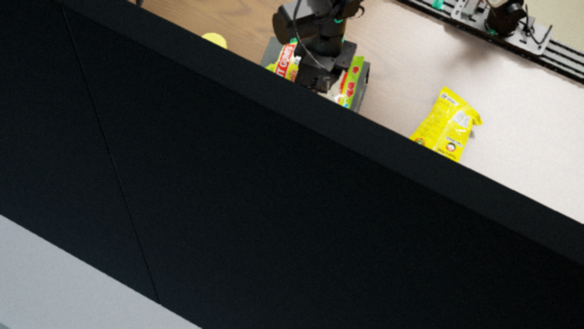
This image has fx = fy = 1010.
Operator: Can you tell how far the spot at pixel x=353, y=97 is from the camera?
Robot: about 190 cm
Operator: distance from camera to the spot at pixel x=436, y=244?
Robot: about 77 cm
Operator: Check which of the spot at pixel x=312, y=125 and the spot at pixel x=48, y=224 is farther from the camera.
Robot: the spot at pixel x=48, y=224
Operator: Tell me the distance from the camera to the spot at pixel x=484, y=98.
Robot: about 199 cm
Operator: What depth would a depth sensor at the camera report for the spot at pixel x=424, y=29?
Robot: about 207 cm
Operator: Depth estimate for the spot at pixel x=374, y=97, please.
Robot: about 199 cm
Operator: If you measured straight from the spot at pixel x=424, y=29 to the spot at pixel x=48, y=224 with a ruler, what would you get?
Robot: about 100 cm
